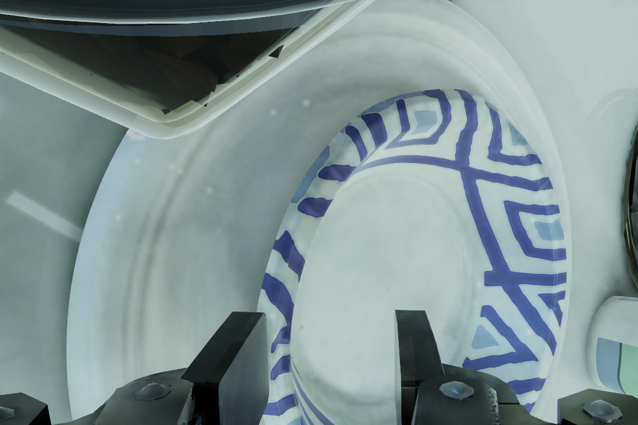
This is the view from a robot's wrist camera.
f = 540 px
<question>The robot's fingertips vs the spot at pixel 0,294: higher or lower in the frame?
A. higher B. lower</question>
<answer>B</answer>
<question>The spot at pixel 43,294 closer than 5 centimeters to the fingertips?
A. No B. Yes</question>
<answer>A</answer>
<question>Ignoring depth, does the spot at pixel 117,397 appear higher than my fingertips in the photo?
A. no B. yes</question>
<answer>A</answer>
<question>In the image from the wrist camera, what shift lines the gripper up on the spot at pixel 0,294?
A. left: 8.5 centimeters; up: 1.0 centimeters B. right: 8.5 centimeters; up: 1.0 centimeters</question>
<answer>A</answer>
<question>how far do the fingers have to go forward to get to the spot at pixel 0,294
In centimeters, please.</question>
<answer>1.2 centimeters</answer>
